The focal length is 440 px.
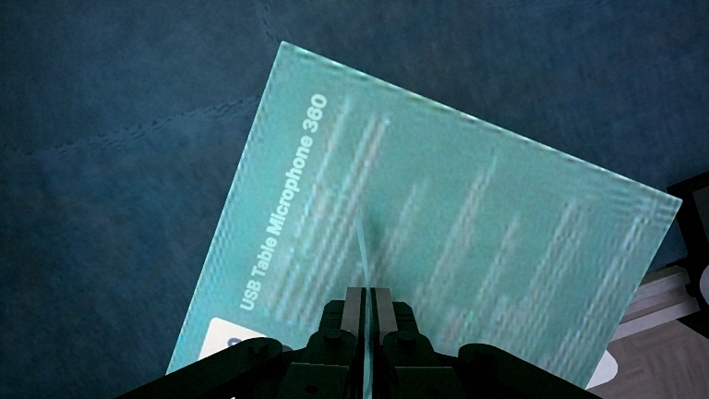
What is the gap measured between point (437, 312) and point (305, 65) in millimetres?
108

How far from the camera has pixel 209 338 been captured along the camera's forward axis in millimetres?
179

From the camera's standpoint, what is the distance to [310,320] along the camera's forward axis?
0.578 feet

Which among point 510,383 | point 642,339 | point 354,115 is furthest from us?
point 642,339

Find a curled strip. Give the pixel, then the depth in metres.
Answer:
(361,234), 0.151 metres

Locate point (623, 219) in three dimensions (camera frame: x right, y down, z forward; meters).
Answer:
(0.101, 0.007, 0.166)

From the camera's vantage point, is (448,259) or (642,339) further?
(642,339)

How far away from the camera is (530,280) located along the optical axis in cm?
17.0

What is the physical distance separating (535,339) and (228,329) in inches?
4.84

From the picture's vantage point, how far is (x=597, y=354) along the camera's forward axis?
174mm

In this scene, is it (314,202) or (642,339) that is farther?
(642,339)

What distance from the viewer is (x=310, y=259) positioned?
6.78 inches

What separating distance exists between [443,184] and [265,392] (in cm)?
9.8

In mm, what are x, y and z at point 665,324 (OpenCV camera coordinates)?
(735, 296, 1040)

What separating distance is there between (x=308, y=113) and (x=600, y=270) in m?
0.126

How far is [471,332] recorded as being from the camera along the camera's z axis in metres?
0.174

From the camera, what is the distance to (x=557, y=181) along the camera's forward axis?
0.539 ft

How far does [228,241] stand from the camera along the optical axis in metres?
0.172
